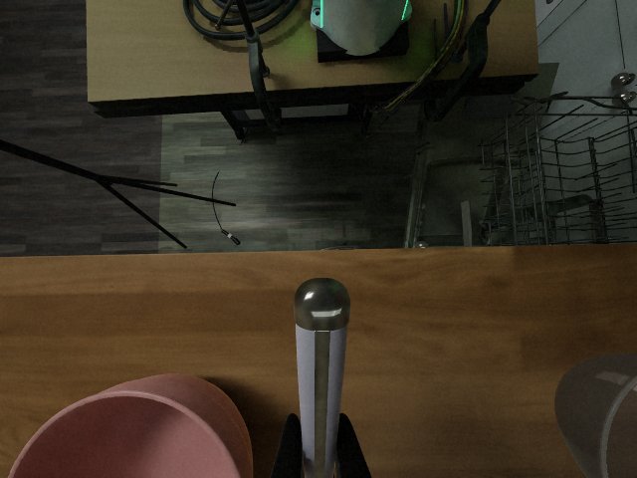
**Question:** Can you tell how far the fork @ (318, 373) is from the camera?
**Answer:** 5.7 cm

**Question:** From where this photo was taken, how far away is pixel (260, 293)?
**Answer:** 27.0 cm

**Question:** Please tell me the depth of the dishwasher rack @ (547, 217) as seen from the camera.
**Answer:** 52.9 cm

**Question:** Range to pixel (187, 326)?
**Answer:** 26.9 cm

